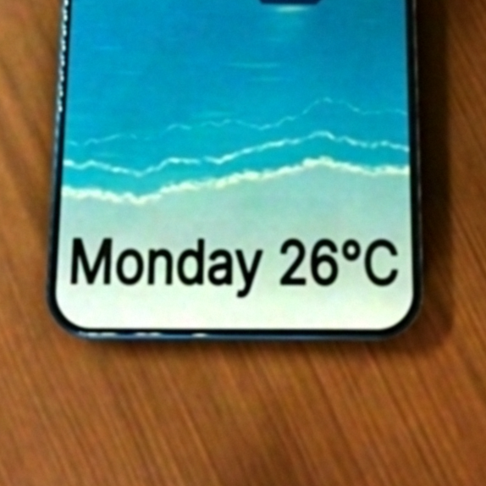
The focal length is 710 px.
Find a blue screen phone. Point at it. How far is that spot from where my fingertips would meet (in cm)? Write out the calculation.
Where the fingertips would meet: pixel (232, 374), depth ≈ 9.6 cm
Blue screen phone: pixel (161, 226), depth ≈ 14.6 cm
Forward = object depth - fingertip depth = 14.6 - 9.6 = 5.0 cm
Right of the fingertips ≈ -1.8 cm
Down from the fingertips ≈ -1.4 cm
Distance = √(forward² + right² + down²) = √(5.0² + (-1.8)² + (-1.4)²) = 5.5 cm
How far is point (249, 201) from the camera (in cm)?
14.7
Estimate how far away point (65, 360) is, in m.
0.15
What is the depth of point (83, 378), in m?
0.15
